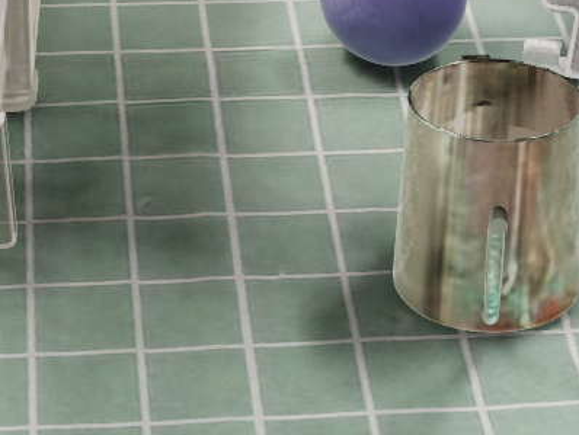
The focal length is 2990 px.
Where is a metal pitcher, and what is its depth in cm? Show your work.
Position in the image: (456, 214)
Endpoints: (487, 333), (489, 55)
Size in pixels = √((489 - 487)² + (333 - 55)²) = 278 px
Actual size ≈ 10.5 cm
Distance = focal length · actual size / size in pixels = 2990 · 10.5 / 278 = 112.9 cm
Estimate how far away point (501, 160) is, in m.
1.06
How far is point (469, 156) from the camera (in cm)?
106.2
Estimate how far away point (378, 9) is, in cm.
124.4
